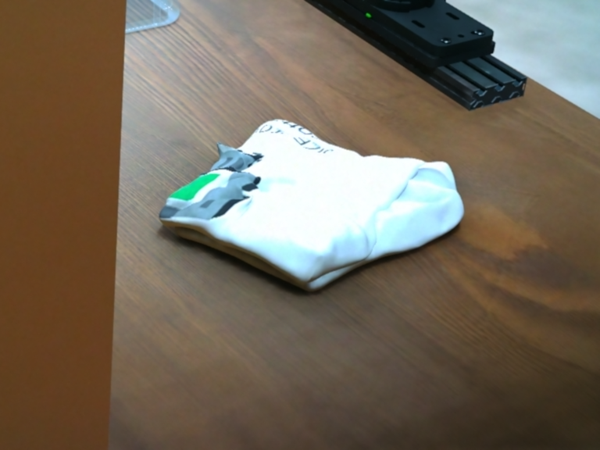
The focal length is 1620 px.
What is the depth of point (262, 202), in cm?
112.7
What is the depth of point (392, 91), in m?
1.38
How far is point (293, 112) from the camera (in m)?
1.33
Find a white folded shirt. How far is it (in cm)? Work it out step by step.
Position in the image: (284, 171)
Edge pixels: (196, 179), (431, 241)
Apparent size = sqrt((431 - 196)**2 + (241 - 179)**2) = 243 px
Physical size ~ 17.5 cm
Depth = focal length * physical size / apparent size = 1620 * 17.5 / 243 = 116.7 cm
